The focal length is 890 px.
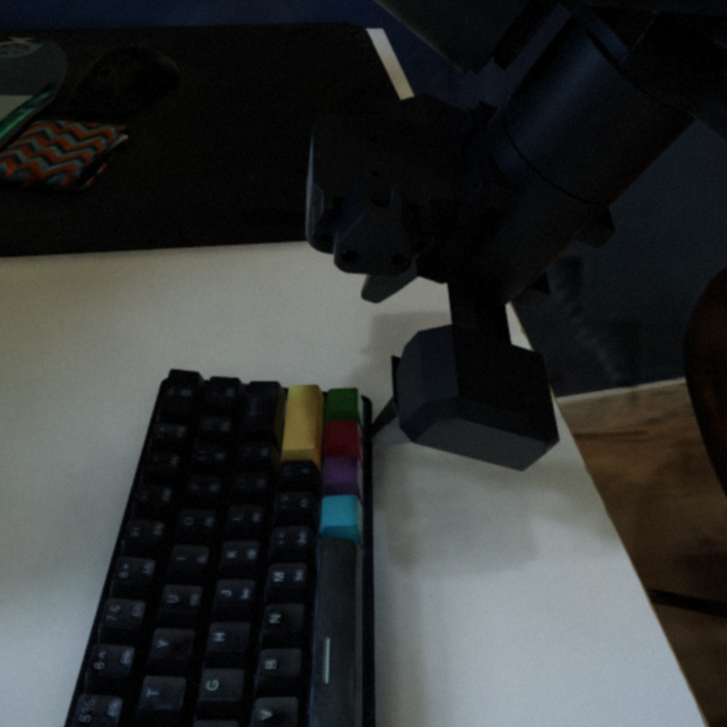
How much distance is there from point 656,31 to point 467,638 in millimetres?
234

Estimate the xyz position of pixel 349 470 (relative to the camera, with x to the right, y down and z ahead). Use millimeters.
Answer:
(-6, 47, 388)

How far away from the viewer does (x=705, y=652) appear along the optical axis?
1.204m

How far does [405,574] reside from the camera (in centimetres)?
37.9

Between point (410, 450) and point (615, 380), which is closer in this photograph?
point (410, 450)

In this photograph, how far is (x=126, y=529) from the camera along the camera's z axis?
34.6cm

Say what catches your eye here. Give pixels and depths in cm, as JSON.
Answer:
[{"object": "zigzag patterned pouch", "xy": [88, 145], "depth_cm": 66.6}]

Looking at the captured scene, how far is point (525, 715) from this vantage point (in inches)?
12.95

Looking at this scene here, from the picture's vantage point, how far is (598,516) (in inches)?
16.04

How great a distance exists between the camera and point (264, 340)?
1.666 ft

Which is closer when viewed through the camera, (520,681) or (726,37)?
(726,37)

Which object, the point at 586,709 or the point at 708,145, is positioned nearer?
the point at 586,709

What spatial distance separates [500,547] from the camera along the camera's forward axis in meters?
0.392

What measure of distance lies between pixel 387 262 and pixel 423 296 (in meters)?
0.220

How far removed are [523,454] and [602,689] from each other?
0.308 feet

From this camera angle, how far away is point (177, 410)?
0.403m

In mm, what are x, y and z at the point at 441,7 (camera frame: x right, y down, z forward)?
(26, -121, 302)

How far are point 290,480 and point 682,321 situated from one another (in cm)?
123.0
